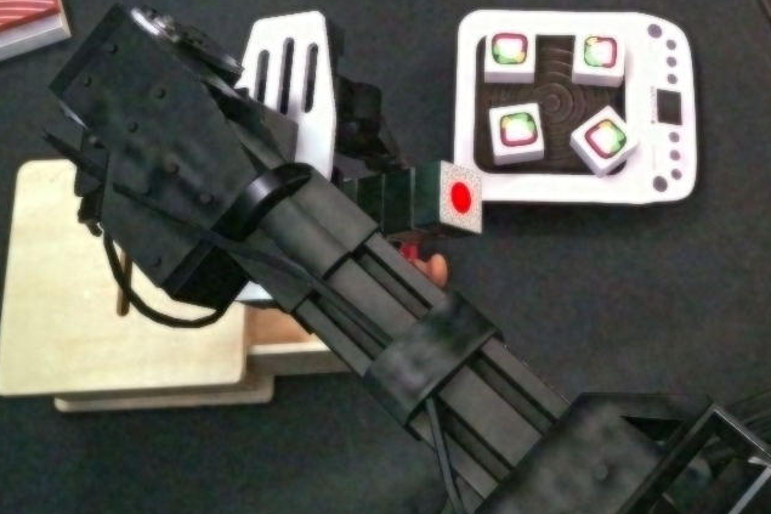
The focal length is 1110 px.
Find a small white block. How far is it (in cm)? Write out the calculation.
Pixel: (606, 69)
Edges: (597, 84), (601, 30)
Size in the image = sqrt((601 - 597)^2 + (84 - 30)^2) = 54 px
Actual size: about 4.1 cm
Depth = focal length * actual size / size in the image = 1110 * 4.1 / 54 = 84.3 cm
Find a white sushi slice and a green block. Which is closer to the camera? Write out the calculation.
White sushi slice: pixel (600, 134), depth: about 80.2 cm
Green block: pixel (447, 196), depth: about 62.8 cm
Compare the depths: 62.8 < 80.2
Closer: green block
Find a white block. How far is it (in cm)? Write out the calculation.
Pixel: (506, 123)
Edges: (513, 105), (520, 161)
Size in the image = sqrt((520 - 513)^2 + (161 - 105)^2) = 56 px
Actual size: about 4.1 cm
Depth = focal length * actual size / size in the image = 1110 * 4.1 / 56 = 81.3 cm
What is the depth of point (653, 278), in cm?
82.4
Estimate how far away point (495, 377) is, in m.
0.367
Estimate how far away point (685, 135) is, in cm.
83.6
